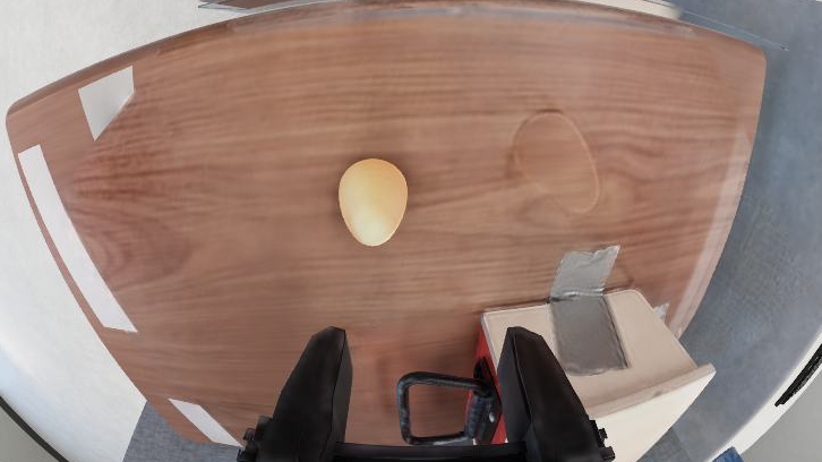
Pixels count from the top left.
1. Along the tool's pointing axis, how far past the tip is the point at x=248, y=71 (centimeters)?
Approximately 8.1 centimeters.
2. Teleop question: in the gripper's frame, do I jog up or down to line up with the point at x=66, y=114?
Up.
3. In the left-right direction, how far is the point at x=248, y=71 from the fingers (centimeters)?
8.3 centimeters to the left.
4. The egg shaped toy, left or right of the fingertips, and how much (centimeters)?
2.5 centimeters to the left.
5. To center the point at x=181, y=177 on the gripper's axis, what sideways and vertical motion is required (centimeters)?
13.2 centimeters to the left; 3.5 centimeters up.
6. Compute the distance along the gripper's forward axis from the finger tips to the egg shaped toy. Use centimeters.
Approximately 4.9 centimeters.
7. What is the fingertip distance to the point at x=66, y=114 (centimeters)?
Approximately 24.2 centimeters.
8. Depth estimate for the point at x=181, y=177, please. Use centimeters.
Approximately 16.7 centimeters.
